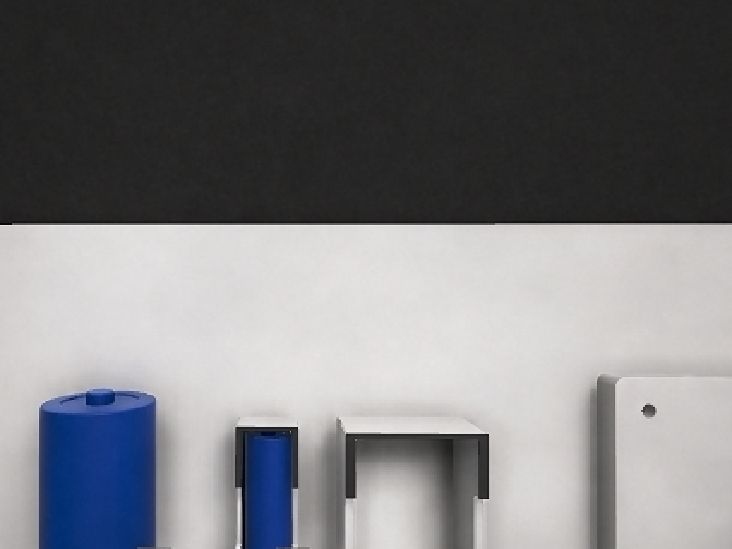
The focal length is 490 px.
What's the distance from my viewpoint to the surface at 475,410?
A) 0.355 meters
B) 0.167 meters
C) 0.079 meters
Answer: B)
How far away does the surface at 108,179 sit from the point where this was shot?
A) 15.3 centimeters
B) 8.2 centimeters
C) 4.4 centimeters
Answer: A)
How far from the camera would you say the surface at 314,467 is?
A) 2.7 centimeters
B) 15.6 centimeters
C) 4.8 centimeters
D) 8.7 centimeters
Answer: B)
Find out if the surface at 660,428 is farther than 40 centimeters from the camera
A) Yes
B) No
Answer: B)
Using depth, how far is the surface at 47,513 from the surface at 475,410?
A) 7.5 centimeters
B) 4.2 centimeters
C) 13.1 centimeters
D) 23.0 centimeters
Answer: C)
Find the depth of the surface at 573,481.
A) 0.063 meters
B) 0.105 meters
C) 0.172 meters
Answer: C)
